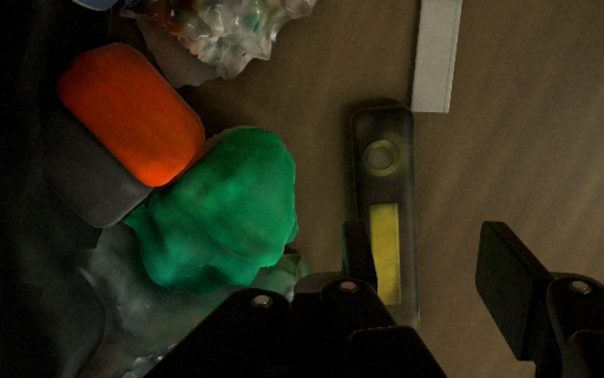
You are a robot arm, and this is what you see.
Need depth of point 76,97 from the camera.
0.184 metres

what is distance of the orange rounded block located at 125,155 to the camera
0.190 metres

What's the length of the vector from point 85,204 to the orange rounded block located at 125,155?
0.024 metres

